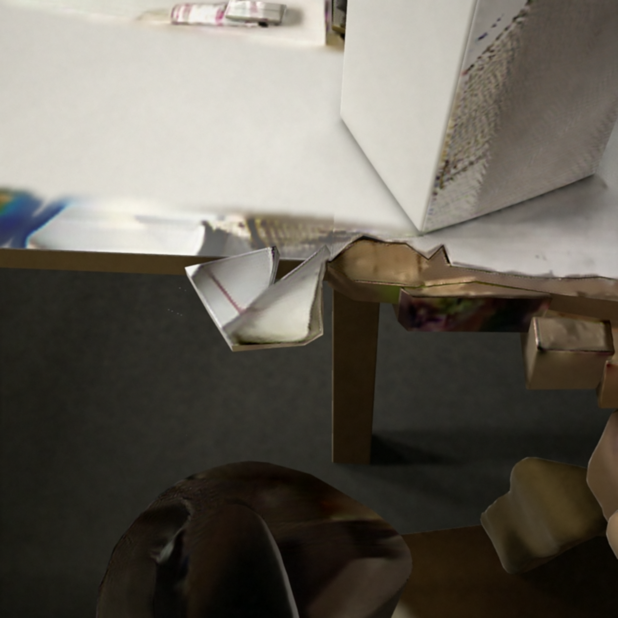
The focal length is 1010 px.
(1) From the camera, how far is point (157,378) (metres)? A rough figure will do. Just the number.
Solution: 1.4
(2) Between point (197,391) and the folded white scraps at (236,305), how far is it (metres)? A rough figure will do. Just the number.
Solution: 0.9
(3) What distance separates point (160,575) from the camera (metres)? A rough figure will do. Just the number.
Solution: 0.7
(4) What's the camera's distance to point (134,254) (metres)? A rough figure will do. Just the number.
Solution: 0.6
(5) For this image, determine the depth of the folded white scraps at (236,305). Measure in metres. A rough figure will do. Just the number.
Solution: 0.5
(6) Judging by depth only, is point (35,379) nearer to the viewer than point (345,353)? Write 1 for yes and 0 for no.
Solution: 0
